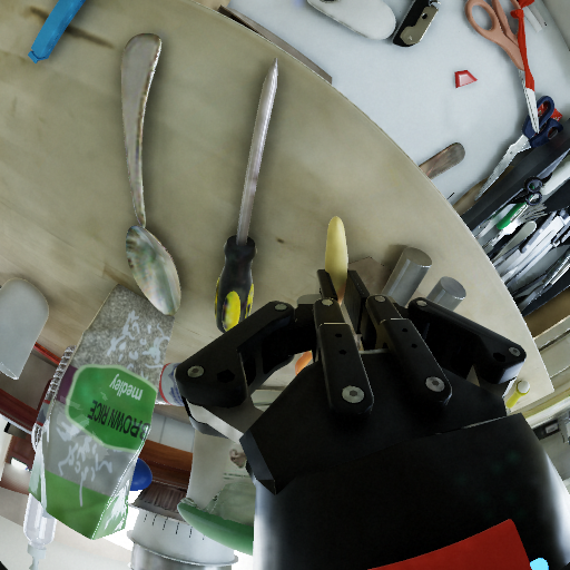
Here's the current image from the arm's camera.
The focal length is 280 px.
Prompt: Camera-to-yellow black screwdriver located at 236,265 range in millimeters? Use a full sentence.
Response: The yellow black screwdriver located at 236,265 lies at roughly 173 mm from the camera.

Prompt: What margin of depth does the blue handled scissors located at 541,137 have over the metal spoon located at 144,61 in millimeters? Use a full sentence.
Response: Taking the metal spoon located at 144,61 as the reference, the blue handled scissors located at 541,137 are farther away by 136 mm.

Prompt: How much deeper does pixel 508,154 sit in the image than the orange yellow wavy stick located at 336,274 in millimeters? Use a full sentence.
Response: In this image, pixel 508,154 is behind the orange yellow wavy stick located at 336,274 by roughly 110 mm.

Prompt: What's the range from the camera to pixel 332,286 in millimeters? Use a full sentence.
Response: Pixel 332,286 lies at roughly 140 mm from the camera.

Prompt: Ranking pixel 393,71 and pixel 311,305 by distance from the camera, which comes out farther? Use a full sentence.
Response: Depth comparison of pixel 393,71 and pixel 311,305: the farther is pixel 393,71.

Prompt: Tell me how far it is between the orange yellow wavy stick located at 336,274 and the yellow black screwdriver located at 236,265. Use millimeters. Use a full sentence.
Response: The yellow black screwdriver located at 236,265 lies at a distance from the orange yellow wavy stick located at 336,274 of about 62 mm.

